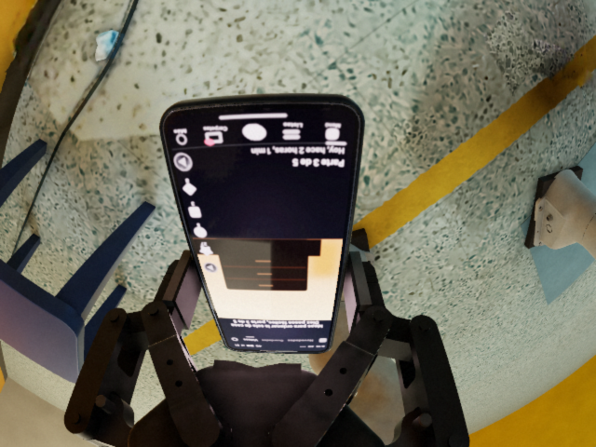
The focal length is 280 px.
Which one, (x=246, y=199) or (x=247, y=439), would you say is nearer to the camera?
(x=247, y=439)

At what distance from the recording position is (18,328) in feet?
0.869

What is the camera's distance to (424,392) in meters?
0.077

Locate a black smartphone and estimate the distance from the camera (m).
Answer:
(274, 296), 0.148 m

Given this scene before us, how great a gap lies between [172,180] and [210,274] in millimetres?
54

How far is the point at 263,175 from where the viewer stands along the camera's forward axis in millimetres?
106

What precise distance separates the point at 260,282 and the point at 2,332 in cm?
56.3

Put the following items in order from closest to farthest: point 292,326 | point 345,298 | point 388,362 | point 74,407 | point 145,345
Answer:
point 74,407 → point 145,345 → point 345,298 → point 292,326 → point 388,362

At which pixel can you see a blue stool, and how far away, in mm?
[40, 315], 240 mm

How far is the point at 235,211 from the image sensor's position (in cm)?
11.6

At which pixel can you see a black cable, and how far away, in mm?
[73,118], 346 mm

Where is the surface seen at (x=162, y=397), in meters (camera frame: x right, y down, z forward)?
(-0.610, 0.782, 1.007)

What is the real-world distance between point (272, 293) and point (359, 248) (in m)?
0.406

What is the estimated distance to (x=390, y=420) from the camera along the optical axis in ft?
0.806

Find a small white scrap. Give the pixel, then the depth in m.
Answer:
(103, 49), 0.304 m

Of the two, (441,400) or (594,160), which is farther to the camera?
(594,160)

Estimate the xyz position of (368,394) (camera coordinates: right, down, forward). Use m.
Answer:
(0.083, 0.202, 0.286)

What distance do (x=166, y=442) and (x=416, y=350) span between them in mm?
91

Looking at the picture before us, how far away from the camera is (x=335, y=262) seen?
13.2cm

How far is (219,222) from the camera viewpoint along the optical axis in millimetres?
119

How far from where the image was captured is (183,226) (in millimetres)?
120
